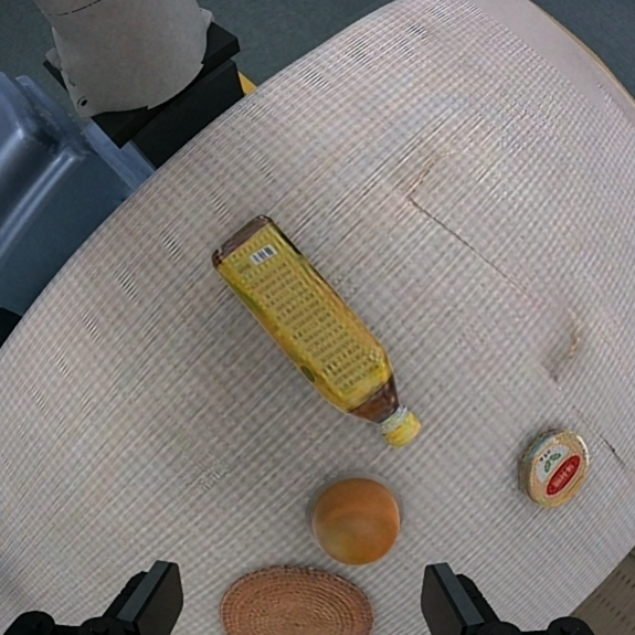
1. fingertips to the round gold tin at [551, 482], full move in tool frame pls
right 23.7 centimeters, down 5.5 centimeters, forward 18.4 centimeters
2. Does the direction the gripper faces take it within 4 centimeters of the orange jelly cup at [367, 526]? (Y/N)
N
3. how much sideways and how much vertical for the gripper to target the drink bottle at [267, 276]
left 2.7 centimeters, up 13.2 centimeters
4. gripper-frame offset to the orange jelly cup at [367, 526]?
right 4.8 centimeters, down 6.1 centimeters, forward 15.7 centimeters
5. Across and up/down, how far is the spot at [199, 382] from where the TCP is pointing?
left 9.4 centimeters, up 4.8 centimeters
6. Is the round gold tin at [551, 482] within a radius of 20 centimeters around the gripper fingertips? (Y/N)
N
